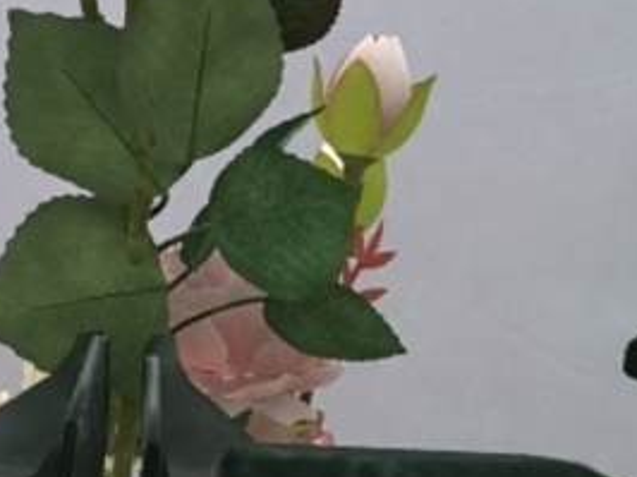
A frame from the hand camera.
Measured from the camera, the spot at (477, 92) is 52.9cm away.
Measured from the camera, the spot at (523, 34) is 53.3cm away.
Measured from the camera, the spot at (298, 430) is 17.9cm away.
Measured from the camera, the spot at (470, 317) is 51.7cm away.
